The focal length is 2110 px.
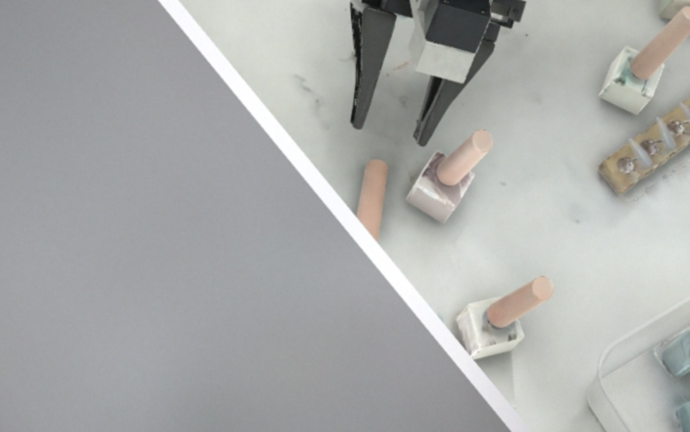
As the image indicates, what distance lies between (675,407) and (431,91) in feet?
0.793

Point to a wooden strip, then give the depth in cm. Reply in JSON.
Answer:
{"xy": [664, 145], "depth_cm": 130.8}

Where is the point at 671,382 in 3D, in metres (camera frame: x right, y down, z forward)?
(0.198, 0.101, 1.281)

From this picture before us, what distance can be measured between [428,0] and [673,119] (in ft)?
0.831

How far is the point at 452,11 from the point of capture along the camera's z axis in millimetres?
1120

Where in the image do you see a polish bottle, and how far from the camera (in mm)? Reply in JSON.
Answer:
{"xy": [426, 196], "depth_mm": 1267}

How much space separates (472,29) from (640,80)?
0.744 feet

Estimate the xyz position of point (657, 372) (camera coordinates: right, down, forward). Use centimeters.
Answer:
(18.9, 9.5, 128.1)

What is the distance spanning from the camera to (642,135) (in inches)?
52.37

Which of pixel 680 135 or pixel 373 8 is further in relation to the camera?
pixel 680 135

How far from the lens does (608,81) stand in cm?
133.3

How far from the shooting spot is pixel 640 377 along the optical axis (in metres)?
1.278

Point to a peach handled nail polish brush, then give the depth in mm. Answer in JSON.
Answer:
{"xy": [374, 181], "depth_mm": 1270}

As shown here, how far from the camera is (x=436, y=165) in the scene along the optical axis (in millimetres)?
1266

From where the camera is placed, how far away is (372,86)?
4.012ft

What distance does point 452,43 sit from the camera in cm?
113.2

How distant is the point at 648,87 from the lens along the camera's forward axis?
1320mm

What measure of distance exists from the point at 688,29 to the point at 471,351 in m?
0.234
